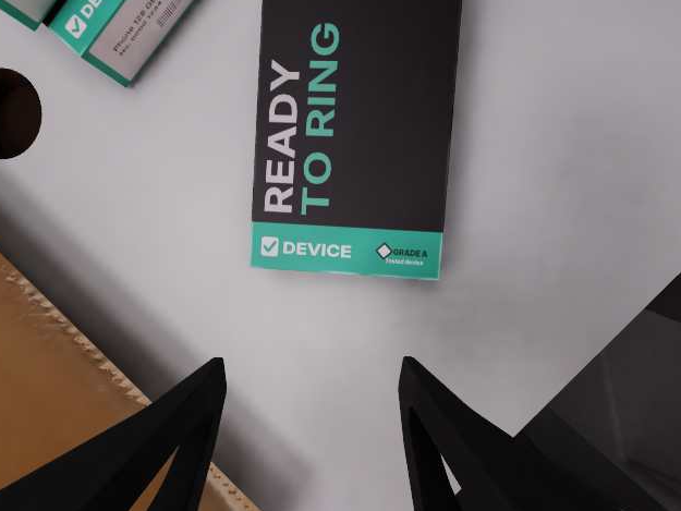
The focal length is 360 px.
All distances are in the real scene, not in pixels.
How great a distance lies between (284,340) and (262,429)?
6.5 centimetres

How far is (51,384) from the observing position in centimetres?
18.5

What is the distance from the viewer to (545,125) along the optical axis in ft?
0.740

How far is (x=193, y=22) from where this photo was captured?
0.242 meters

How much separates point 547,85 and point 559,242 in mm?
95

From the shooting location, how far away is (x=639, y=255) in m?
0.222

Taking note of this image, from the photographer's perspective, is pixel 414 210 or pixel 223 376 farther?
pixel 414 210

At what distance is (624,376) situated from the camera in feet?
1.642

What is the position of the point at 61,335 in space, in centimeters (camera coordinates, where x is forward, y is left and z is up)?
(20.0, 15.9, -4.6)

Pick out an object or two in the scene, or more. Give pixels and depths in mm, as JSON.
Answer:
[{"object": "black box", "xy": [343, 117], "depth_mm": 195}]

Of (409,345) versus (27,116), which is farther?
(27,116)

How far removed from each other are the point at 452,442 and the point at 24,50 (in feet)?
1.150

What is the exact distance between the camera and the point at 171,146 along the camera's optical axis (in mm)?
244

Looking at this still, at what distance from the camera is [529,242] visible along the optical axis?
8.94 inches

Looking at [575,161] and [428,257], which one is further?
[575,161]

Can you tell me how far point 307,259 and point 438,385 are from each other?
12.0cm

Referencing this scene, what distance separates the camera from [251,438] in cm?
24.2

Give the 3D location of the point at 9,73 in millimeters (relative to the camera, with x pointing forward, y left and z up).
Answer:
(261, 240, 131)
